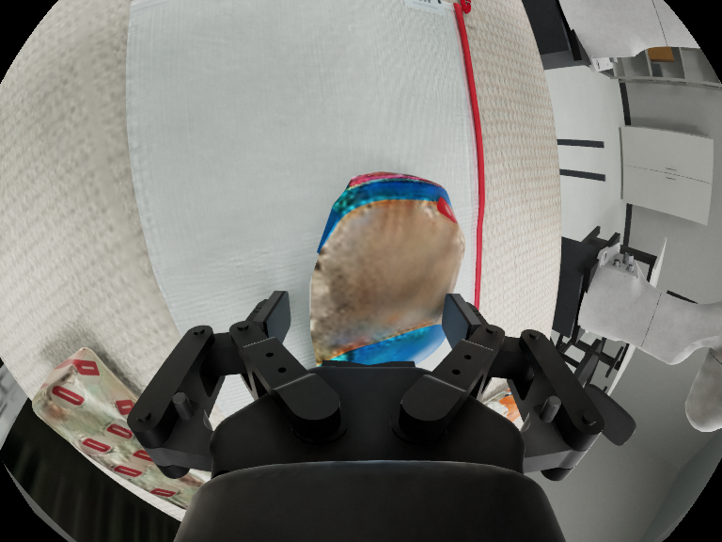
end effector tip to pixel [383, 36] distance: 17 cm
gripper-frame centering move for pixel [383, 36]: Right by 1 cm / up by 17 cm
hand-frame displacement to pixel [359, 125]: Left by 0 cm / up by 10 cm / forward by 3 cm
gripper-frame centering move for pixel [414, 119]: Right by 3 cm / up by 11 cm
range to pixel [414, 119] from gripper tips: 12 cm
